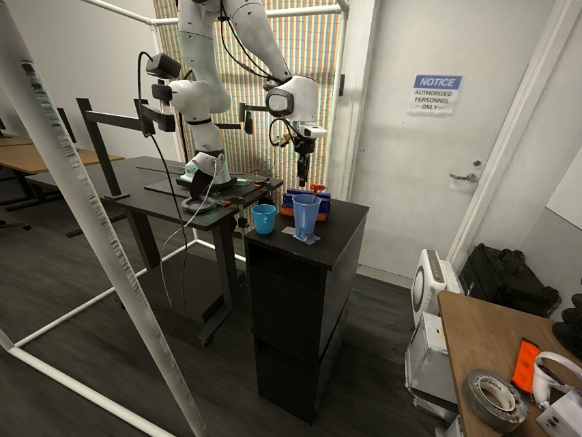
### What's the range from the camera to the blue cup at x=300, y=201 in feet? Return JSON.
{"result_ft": 2.4}

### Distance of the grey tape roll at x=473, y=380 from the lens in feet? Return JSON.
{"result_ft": 1.6}

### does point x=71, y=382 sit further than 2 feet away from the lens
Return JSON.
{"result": true}

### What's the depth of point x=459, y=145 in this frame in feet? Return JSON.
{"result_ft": 4.5}

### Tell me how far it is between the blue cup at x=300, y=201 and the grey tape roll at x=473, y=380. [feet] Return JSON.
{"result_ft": 2.2}

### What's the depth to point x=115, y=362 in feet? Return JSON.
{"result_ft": 4.4}

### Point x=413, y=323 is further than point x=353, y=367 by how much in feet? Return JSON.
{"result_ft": 0.8}

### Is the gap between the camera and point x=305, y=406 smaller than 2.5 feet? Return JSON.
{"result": false}

